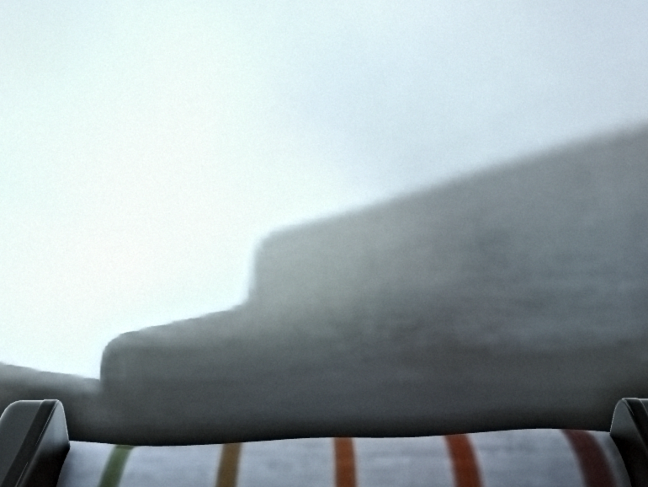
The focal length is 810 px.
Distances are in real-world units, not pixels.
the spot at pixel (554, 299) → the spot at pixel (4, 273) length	0.07 m
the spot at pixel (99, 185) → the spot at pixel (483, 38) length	0.05 m
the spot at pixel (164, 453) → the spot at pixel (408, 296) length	0.04 m
